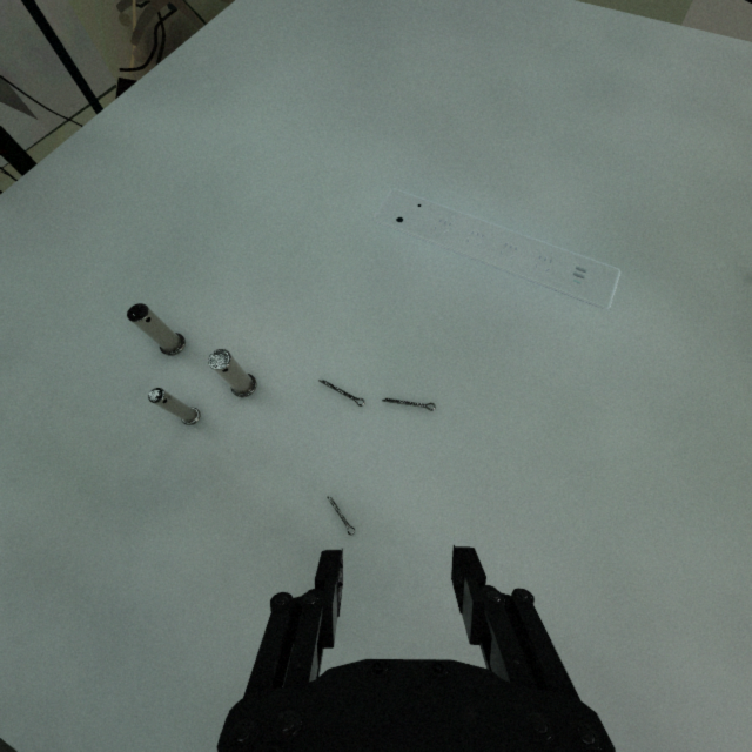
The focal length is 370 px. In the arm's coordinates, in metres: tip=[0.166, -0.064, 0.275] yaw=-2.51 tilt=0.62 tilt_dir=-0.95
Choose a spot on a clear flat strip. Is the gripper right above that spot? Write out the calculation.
Clear flat strip: at (482, 247)
Where the gripper would land: (387, 546)
Error right in the image ≈ 0.120 m
Error up in the image ≈ 0.320 m
Image right, in the arm's axes = (cos(yaw), sin(yaw)) = (cos(-2.51), sin(-2.51)) = (-0.807, -0.590)
Image up, in the arm's axes = (-sin(yaw), cos(yaw)) = (0.590, -0.807)
Move = error right × image right + error up × image up = 0.120 × (-0.807, -0.590) + 0.320 × (0.590, -0.807) = (0.092, -0.329) m
Goal = tip + move = (0.166, -0.064) + (0.092, -0.329) = (0.258, -0.393) m
Length of the move = √(0.092² + (-0.329)²) = 0.342 m
Lined up (within 0.02 m)? 0.342 ≥ 0.02, so no
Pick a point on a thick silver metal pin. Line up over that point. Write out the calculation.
Thick silver metal pin: at (140, 316)
Where the gripper would land: (387, 546)
Error right in the image ≈ -0.219 m
Error up in the image ≈ 0.194 m
Image right, in the arm's axes = (cos(yaw), sin(yaw)) = (cos(-2.51), sin(-2.51)) = (-0.807, -0.590)
Image up, in the arm's axes = (-sin(yaw), cos(yaw)) = (0.590, -0.807)
Move = error right × image right + error up × image up = -0.219 × (-0.807, -0.590) + 0.194 × (0.590, -0.807) = (0.291, -0.027) m
Goal = tip + move = (0.166, -0.064) + (0.291, -0.027) = (0.457, -0.091) m
Length of the move = √(0.291² + (-0.027)²) = 0.292 m
Lined up to begin with (within 0.02 m)? 0.292 ≥ 0.02, so no
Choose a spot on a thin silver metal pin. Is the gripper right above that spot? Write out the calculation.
Thin silver metal pin: at (172, 403)
Where the gripper would land: (387, 546)
Error right in the image ≈ -0.183 m
Error up in the image ≈ 0.116 m
Image right, in the arm's axes = (cos(yaw), sin(yaw)) = (cos(-2.51), sin(-2.51)) = (-0.807, -0.590)
Image up, in the arm's axes = (-sin(yaw), cos(yaw)) = (0.590, -0.807)
Move = error right × image right + error up × image up = -0.183 × (-0.807, -0.590) + 0.116 × (0.590, -0.807) = (0.216, 0.014) m
Goal = tip + move = (0.166, -0.064) + (0.216, 0.014) = (0.382, -0.050) m
Length of the move = √(0.216² + 0.014²) = 0.216 m
Lined up (within 0.02 m)? 0.216 ≥ 0.02, so no
